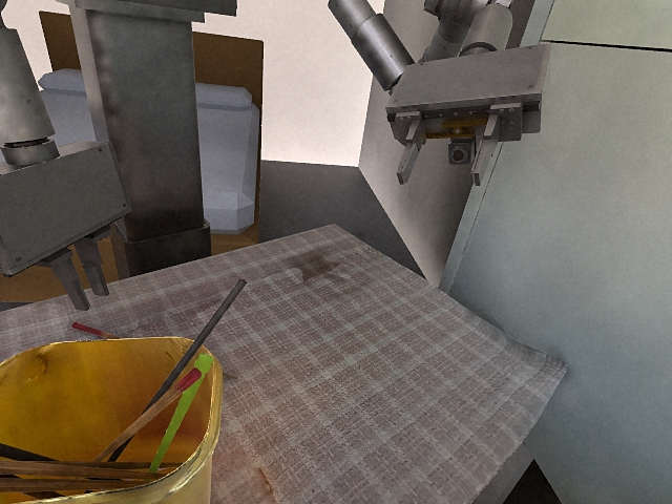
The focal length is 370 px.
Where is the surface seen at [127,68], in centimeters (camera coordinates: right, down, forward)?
(-30.3, -26.7, 54.5)

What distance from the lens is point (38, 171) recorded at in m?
0.34

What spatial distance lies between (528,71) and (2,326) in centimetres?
64.8

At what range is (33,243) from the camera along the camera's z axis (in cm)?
34.6

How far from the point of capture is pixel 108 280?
1518mm

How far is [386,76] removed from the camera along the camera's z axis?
769 millimetres

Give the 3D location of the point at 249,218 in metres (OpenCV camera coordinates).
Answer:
(-0.357, -0.136, 1.544)

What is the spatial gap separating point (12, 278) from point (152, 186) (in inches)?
49.18

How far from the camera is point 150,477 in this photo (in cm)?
28.4

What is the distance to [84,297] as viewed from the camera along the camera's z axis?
1.383ft

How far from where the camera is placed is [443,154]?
1881mm

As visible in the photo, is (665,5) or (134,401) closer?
(134,401)

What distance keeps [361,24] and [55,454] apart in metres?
0.82

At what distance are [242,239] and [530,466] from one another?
1226 mm

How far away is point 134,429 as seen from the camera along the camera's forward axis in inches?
9.73

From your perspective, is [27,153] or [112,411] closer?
[112,411]

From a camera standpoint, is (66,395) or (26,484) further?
(66,395)
